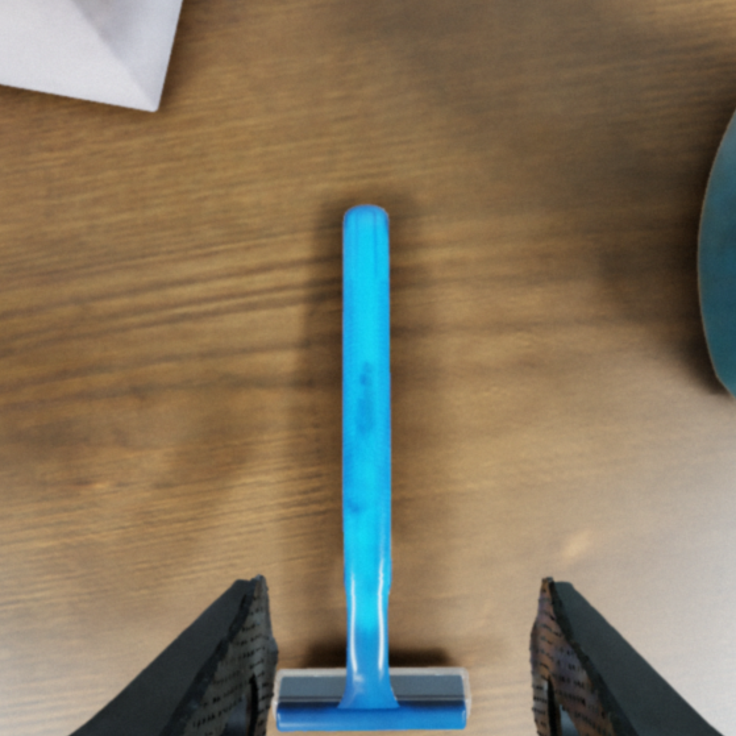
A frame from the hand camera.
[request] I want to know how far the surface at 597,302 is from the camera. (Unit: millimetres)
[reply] About 156 millimetres
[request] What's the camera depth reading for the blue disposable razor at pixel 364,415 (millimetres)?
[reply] About 138 millimetres
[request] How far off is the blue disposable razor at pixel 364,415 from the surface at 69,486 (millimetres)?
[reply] About 72 millimetres
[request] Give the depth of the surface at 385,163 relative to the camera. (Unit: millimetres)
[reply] About 159 millimetres
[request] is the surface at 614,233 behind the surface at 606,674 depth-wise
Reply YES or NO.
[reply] YES
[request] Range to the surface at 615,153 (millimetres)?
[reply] About 158 millimetres
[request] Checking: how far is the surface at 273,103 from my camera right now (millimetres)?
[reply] About 161 millimetres
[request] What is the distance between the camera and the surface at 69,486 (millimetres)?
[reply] About 156 millimetres
